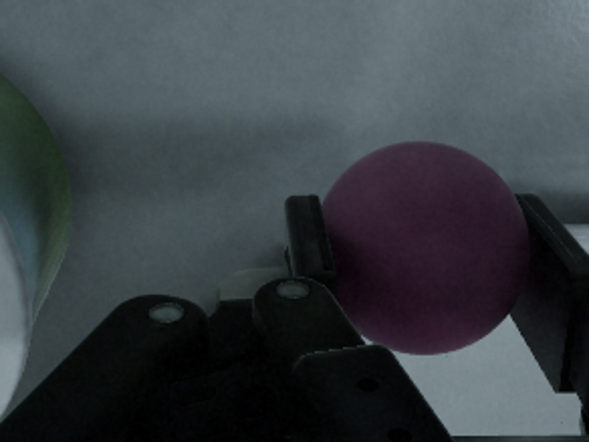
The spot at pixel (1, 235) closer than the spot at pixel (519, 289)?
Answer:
no
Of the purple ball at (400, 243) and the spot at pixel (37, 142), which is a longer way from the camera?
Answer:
spot at pixel (37, 142)
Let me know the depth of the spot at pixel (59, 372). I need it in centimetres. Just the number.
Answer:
10.7
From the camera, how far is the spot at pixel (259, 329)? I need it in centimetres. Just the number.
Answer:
12.3
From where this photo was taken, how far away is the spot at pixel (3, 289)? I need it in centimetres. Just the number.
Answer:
18.3
